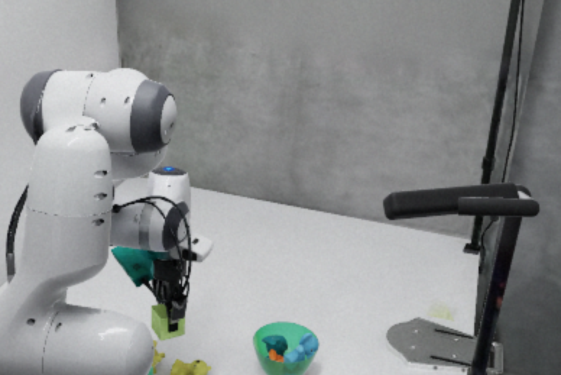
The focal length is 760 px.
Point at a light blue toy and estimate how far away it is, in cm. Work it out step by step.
Pixel: (301, 351)
Endpoints: (291, 361), (315, 337)
Apparent size = √((315 - 291)² + (361 - 337)²) = 34 px
True size ≈ 7.7 cm
Depth = focal length · true size / apparent size = 760 · 7.7 / 34 = 172.1 cm
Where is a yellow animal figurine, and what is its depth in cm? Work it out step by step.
Pixel: (181, 369)
Endpoints: (170, 372), (207, 372)
Apparent size = 207 - 170 = 37 px
True size ≈ 8.2 cm
Depth = focal length · true size / apparent size = 760 · 8.2 / 37 = 168.4 cm
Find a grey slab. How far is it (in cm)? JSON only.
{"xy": [420, 348], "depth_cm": 183.1}
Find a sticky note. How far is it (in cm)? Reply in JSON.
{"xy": [440, 310], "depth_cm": 202.0}
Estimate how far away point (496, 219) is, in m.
2.302
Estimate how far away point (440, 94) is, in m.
2.252
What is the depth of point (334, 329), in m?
1.914
